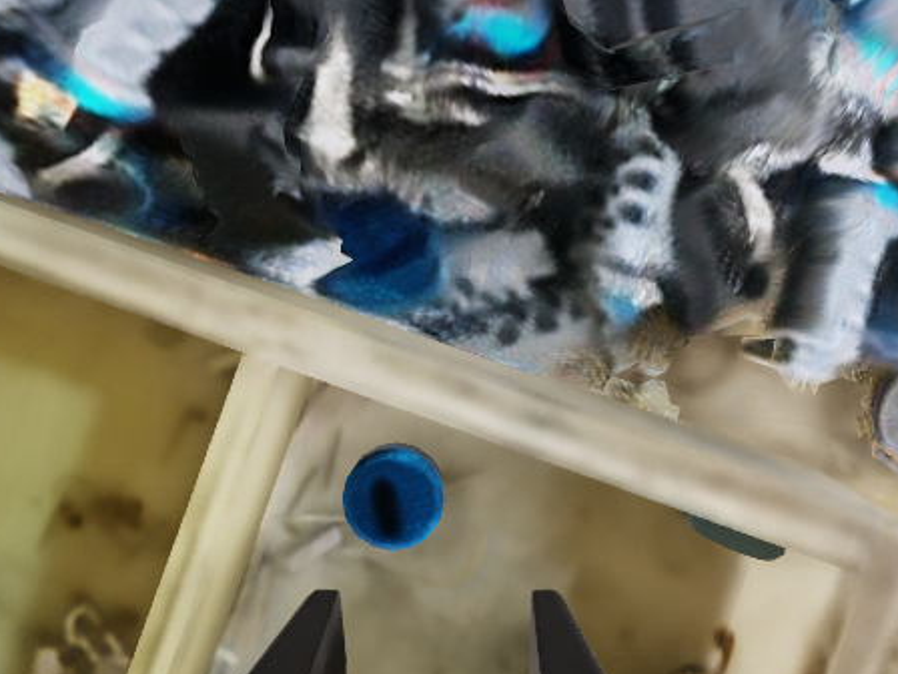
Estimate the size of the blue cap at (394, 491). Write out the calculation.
Physical size ≈ 1.6 cm
Endpoints: (380, 548), (406, 444)
Size in pixels = √((406 - 380)² + (548 - 444)²) = 107 px
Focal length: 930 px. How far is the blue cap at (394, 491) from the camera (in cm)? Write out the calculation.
Distance = focal length × physical size / size in pixels = 930 × 1.6 / 107 = 13.9 cm
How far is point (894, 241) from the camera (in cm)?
14.2
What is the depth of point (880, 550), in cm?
11.2
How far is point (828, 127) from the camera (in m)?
0.12
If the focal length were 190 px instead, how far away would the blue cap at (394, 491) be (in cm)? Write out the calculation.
Distance = focal length × physical size / size in pixels = 190 × 1.6 / 107 = 2.8 cm
